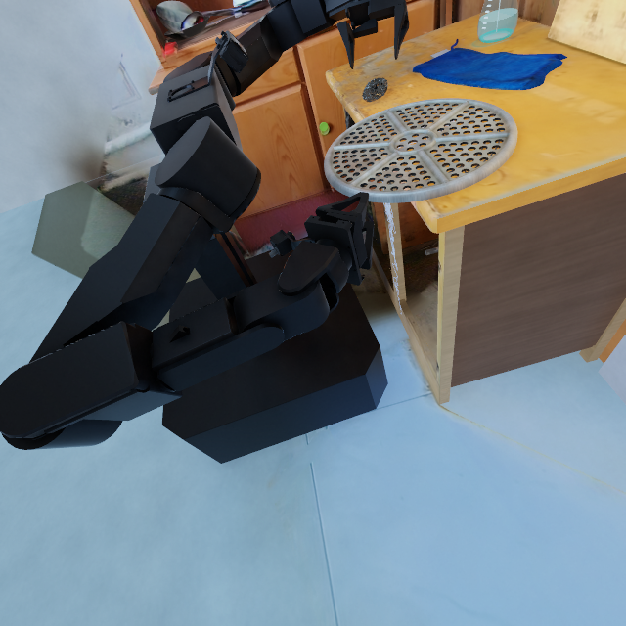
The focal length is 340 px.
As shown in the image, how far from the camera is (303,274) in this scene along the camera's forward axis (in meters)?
0.40

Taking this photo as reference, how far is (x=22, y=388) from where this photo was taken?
374mm

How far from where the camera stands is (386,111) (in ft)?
2.20

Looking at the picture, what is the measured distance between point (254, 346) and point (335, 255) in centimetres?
14.5

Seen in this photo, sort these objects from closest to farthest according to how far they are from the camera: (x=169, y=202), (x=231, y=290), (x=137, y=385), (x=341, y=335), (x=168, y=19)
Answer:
(x=137, y=385), (x=169, y=202), (x=231, y=290), (x=341, y=335), (x=168, y=19)

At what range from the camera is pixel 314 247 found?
422 mm

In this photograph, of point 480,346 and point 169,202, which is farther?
point 480,346

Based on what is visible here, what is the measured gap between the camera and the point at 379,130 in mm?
636

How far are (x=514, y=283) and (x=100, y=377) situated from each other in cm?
67.9

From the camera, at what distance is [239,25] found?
114.1 centimetres

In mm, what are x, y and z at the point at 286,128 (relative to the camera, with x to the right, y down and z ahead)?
(-97, -667, 1244)

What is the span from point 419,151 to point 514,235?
0.20 metres

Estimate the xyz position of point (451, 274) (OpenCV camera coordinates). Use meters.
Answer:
(0.238, -0.066, 0.591)

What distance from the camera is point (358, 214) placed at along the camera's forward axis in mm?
423

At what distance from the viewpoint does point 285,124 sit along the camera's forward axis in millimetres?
1234

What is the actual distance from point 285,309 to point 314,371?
514mm

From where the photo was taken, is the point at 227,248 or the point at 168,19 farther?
the point at 168,19
